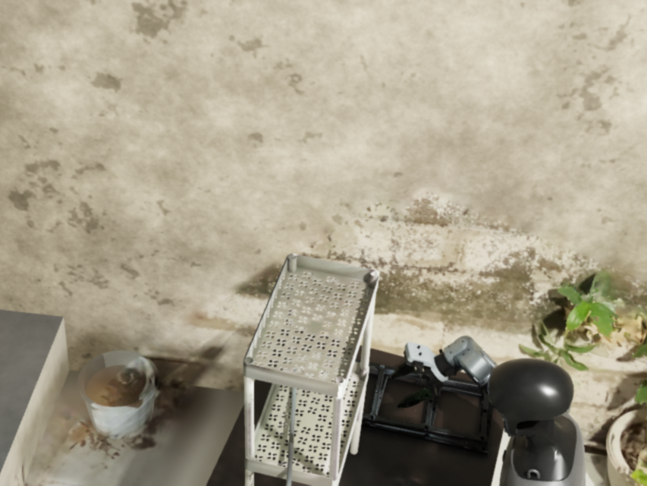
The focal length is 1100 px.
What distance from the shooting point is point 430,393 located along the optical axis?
2324mm

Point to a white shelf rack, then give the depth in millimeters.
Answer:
[321, 383], 1845 millimeters

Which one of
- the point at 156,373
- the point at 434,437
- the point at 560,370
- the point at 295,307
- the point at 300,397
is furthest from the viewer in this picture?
the point at 156,373

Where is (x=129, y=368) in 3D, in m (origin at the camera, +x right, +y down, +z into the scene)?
(-0.592, 0.383, 3.330)

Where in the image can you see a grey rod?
(293, 394)

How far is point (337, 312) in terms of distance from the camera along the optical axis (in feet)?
6.613

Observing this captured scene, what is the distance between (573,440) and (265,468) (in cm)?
56.1

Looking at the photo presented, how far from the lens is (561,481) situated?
1896 mm

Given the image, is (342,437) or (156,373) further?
(156,373)

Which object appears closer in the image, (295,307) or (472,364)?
(295,307)

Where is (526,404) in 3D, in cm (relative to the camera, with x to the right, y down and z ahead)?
(33.7, 26.7, 182.2)

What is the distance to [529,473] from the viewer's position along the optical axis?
6.230ft

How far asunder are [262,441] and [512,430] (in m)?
0.498

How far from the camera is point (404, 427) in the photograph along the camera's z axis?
2442 mm

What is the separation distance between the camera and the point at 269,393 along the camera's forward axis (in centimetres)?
216.4

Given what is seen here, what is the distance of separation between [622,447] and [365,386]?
1.276 metres

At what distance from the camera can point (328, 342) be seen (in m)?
1.956

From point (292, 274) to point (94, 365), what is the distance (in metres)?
1.392

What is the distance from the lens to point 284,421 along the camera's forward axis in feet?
7.027
